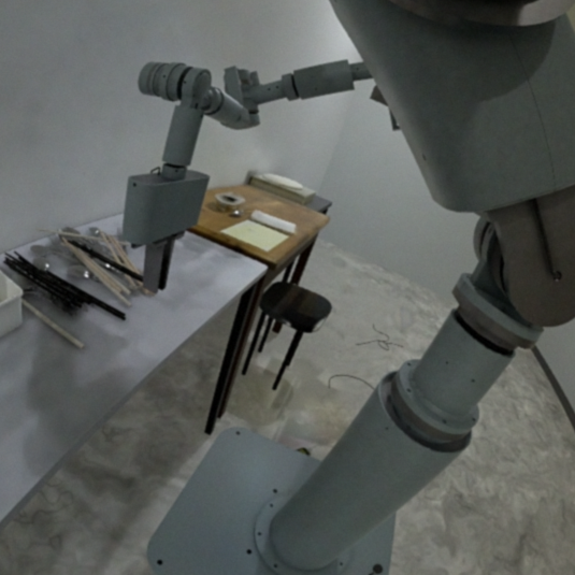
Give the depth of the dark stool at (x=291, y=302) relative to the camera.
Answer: It's about 147.7 cm away.
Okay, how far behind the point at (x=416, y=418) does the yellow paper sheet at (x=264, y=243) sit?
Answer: Looks like 67.1 cm.
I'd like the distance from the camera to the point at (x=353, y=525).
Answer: Roughly 43.5 cm.
